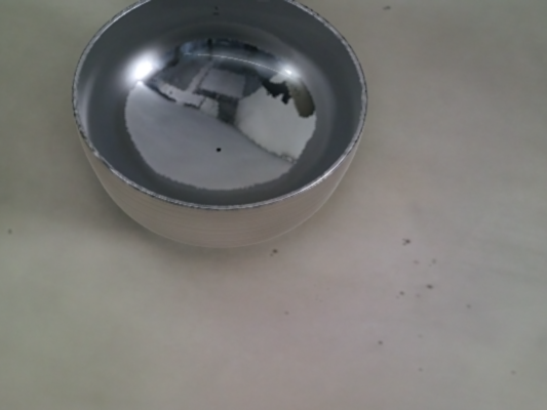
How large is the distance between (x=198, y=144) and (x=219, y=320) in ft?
0.323

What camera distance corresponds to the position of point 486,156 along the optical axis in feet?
2.560

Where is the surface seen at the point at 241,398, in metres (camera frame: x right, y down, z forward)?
(-0.015, 0.088, 0.693)

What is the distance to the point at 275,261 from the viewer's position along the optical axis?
0.737 metres

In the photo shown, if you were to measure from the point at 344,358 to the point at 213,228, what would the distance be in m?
0.088

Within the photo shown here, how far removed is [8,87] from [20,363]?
166mm

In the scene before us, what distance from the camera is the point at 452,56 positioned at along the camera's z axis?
32.24 inches

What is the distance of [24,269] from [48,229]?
0.084ft

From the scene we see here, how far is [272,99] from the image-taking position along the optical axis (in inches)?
30.33

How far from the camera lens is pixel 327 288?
2.394 feet

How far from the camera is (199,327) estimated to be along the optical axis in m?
0.714

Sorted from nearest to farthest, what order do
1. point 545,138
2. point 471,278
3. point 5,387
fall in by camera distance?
point 5,387, point 471,278, point 545,138

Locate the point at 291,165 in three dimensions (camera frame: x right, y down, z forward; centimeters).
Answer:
(0.9, -2.0, 75.1)

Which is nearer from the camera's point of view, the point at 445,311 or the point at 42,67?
the point at 445,311

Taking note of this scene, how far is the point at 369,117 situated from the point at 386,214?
0.062 metres

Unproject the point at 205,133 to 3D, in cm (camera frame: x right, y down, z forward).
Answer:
(-3.4, -3.6, 76.8)

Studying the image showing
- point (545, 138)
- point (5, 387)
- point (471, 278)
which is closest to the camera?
point (5, 387)

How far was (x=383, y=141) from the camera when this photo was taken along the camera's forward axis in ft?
2.569

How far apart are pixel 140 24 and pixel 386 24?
152 mm

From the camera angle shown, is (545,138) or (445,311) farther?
(545,138)

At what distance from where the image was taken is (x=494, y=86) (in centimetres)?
80.8

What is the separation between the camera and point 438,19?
2.737 feet

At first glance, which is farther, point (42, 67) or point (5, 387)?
point (42, 67)
